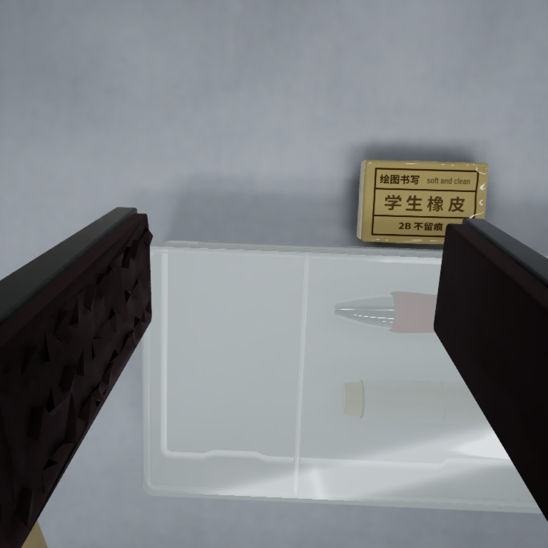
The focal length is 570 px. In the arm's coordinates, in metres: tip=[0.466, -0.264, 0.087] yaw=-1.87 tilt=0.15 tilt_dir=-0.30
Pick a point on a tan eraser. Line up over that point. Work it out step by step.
Tan eraser: pixel (411, 193)
Where the gripper would land: (291, 230)
Offset right in the image ≈ 0.031 m
Offset up in the image ≈ 0.013 m
Image right, in the arm's axes = (cos(yaw), sin(yaw)) = (cos(-1.87), sin(-1.87)) = (-0.295, -0.956)
Image up, in the arm's axes = (-sin(yaw), cos(yaw)) = (0.956, -0.295)
Move = offset right × image right + offset up × image up = 0.031 × (-0.295, -0.956) + 0.013 × (0.956, -0.295) = (0.003, -0.033) m
Goal = tip + move = (0.466, -0.264) + (0.003, -0.033) = (0.469, -0.297) m
Length of the move = √(0.003² + (-0.033)²) = 0.033 m
Lined up before moving (within 0.02 m)? 0.033 ≥ 0.02, so no
